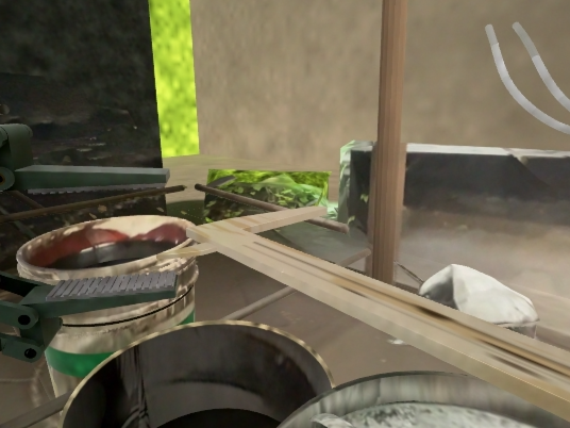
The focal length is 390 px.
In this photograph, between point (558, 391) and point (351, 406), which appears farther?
point (351, 406)

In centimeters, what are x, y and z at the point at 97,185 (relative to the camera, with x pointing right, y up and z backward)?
(-9.7, 1.5, -19.8)

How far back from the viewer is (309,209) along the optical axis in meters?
0.253

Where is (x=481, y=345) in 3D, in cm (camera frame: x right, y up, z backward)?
(5.3, -3.6, -10.8)

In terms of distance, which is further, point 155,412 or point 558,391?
point 155,412

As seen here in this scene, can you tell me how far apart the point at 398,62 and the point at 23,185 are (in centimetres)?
91.4

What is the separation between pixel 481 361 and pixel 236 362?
55.1 centimetres

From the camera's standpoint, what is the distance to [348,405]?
288mm

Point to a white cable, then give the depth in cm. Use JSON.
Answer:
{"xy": [538, 63], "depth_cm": 99.4}

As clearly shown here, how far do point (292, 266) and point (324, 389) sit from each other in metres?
0.381

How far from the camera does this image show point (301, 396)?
21.61 inches

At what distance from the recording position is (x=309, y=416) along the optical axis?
26.7 cm

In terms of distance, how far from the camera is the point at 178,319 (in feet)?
2.201

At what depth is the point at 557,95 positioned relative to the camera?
0.960 meters

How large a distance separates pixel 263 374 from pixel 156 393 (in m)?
0.158

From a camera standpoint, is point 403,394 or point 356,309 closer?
point 356,309

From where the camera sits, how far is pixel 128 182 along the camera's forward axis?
201mm

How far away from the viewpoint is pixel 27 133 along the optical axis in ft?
0.670
